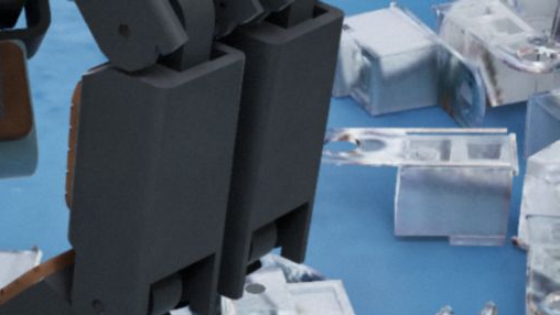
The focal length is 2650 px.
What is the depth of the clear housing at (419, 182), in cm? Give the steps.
Real size ≈ 2.4 cm
Opposite edges: (419, 235), (420, 128)
Apparent size = √((420 - 419)² + (235 - 128)²) = 107 px
Distance from the camera = focal length × real size / apparent size = 2650 × 2.4 / 107 = 59.4 cm
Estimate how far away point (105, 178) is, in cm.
40.3
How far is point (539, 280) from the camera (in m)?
0.523
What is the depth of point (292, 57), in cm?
41.4
